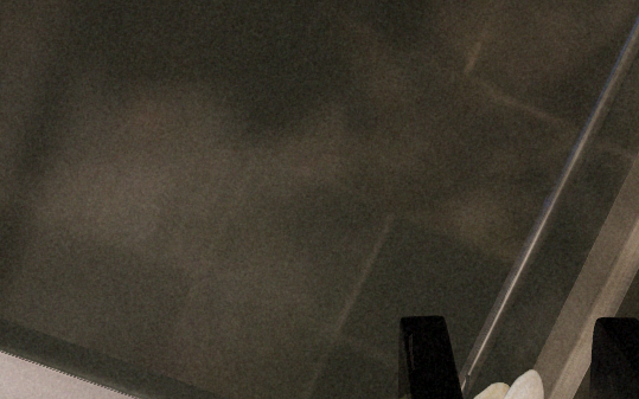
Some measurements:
**Question:** Distance from camera: which is greater, the surface at (534, 380) or the surface at (619, 397)?
**Answer:** The surface at (534, 380).

**Question:** From the camera's point of view, is the surface at (600, 320) more than 3 inches away?
**Answer:** Yes.

**Question:** Distance, the surface at (619, 397) to the surface at (440, 333)? Round it.
**Answer:** ~1 inch.

**Question:** Please tell me the depth of the surface at (414, 346) as seen from the camera. Round it.
**Answer:** ~6 inches.

**Question:** I want to know how far the surface at (534, 380) is from the surface at (414, 346). Round it.
**Answer:** ~3 inches.

**Question:** What's the depth to the surface at (620, 320)? Round it.
**Answer:** ~6 inches.

**Question:** How far from the camera would you say the surface at (401, 336) is? Round it.
**Answer:** ~6 inches.

